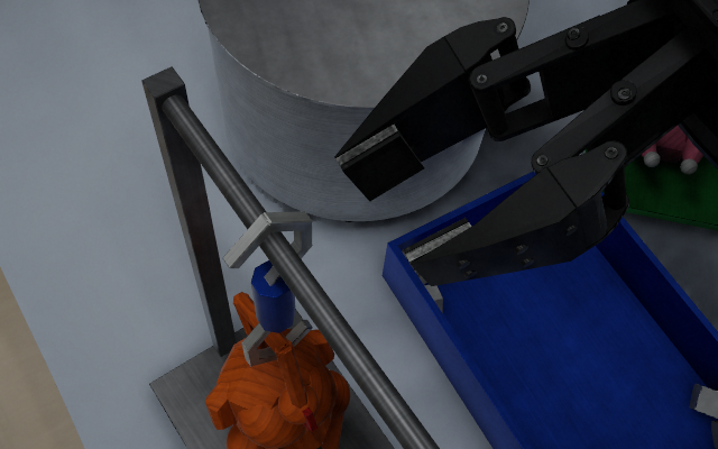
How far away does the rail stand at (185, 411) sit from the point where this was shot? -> 39.6 centimetres
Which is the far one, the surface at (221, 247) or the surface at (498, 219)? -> the surface at (221, 247)
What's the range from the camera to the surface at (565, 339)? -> 42.7 centimetres
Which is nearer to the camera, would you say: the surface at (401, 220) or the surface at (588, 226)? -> the surface at (588, 226)
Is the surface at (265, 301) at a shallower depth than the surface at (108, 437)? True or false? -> true
